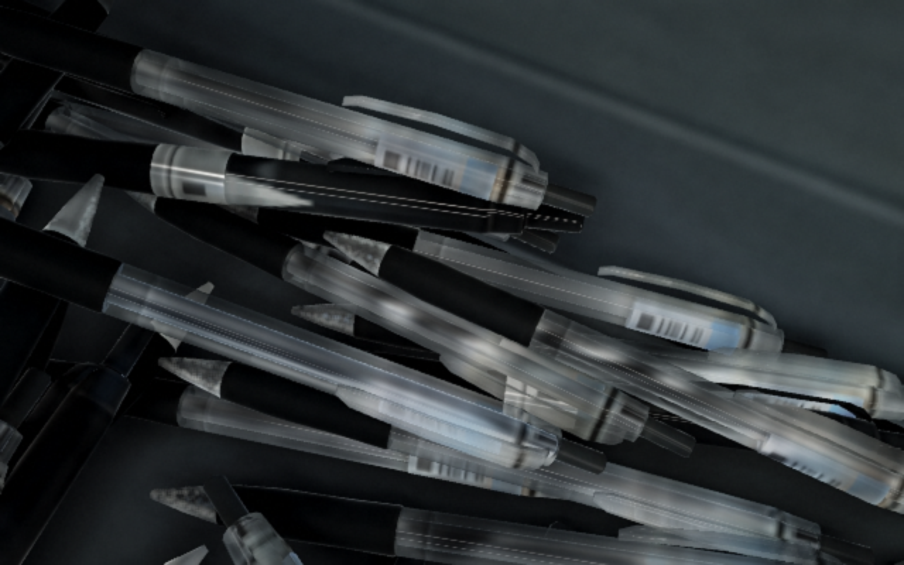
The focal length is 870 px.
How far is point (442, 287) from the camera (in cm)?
17.7
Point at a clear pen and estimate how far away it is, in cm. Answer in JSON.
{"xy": [496, 432], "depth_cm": 15.2}
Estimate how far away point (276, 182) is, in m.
0.172
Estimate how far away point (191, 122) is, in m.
0.205
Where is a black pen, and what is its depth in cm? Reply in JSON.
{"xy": [91, 410], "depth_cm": 15.9}
